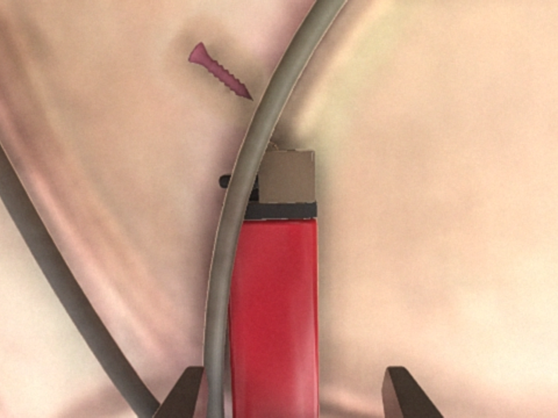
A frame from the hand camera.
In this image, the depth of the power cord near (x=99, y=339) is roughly 4.0 in.
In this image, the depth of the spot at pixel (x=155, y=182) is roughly 4.5 in.
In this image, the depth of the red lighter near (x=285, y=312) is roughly 4.2 in.
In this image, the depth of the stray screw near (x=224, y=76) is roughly 4.1 in.
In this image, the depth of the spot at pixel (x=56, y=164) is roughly 4.5 in.
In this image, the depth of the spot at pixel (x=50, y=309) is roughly 4.8 in.
